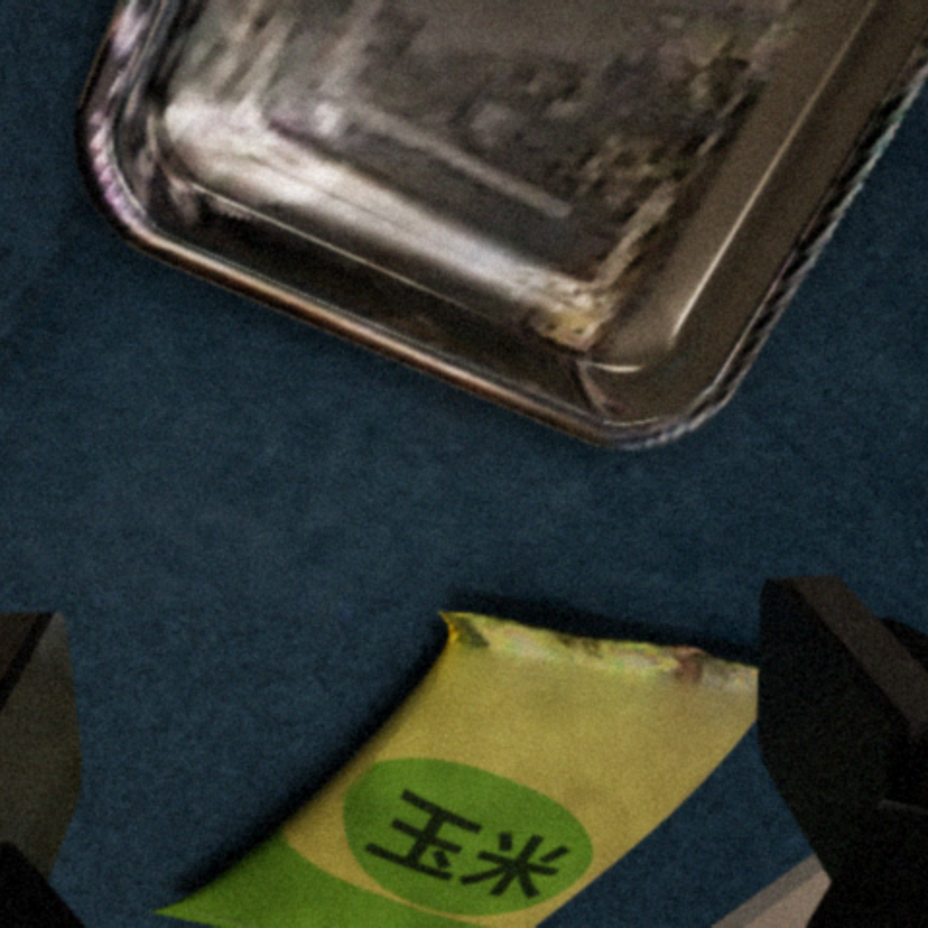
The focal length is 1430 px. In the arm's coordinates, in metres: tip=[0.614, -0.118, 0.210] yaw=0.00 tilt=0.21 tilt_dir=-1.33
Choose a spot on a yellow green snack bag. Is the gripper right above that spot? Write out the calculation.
Yellow green snack bag: at (509, 812)
Spot straight below the gripper: (320, 110)
Gap right in the picture ≈ 0.044 m
Gap up in the picture ≈ -0.217 m
Picture right, in the arm's axes = (cos(yaw), sin(yaw)) = (cos(0.00), sin(0.00)) = (1.000, 0.000)
Picture up, in the arm's axes = (-sin(yaw), cos(yaw)) = (0.000, 1.000)
Move = gap right × picture right + gap up × picture up = 0.044 × (1.000, 0.000) + (-0.217) × (0.000, 1.000) = (0.044, -0.217) m
New position = tip + move = (0.614, -0.118) + (0.044, -0.217) = (0.658, -0.335) m
Length of the move = √(0.044² + (-0.217)²) = 0.221 m
Lined up (within 0.02 m)? 0.221 ≥ 0.02, so no
